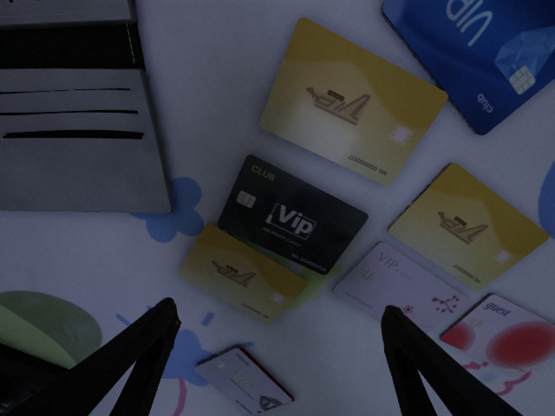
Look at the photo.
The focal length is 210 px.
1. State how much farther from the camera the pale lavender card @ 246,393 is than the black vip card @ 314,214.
Roughly 6.8cm farther from the camera.
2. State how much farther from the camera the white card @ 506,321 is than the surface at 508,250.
Roughly 2.1cm farther from the camera.
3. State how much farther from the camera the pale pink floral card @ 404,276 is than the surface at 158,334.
Roughly 7.0cm farther from the camera.
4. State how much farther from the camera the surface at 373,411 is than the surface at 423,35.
Roughly 11.1cm farther from the camera.
